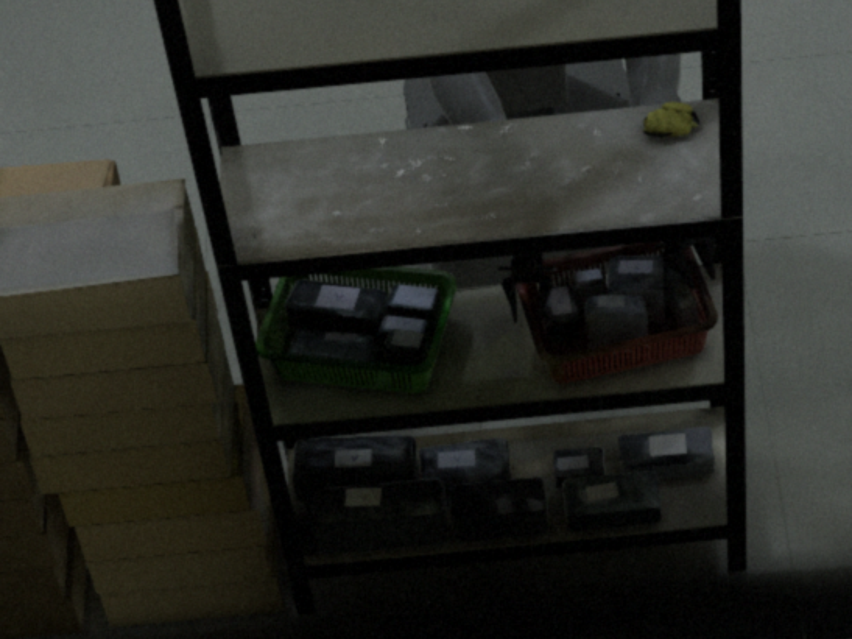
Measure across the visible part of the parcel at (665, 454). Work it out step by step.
Real size ≈ 18.4 cm
Edge pixels: (620, 458), (713, 450)
Size in pixels = sqrt((713 - 620)^2 + (458 - 450)^2) = 93 px
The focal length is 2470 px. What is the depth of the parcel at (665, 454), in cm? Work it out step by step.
Distance = focal length * real size / size in pixels = 2470 * 18.4 / 93 = 488.7 cm
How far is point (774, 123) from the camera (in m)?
5.79
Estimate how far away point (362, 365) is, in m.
4.48
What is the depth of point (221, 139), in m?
4.41
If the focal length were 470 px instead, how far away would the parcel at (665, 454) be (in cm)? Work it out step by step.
Distance = focal length * real size / size in pixels = 470 * 18.4 / 93 = 93.0 cm
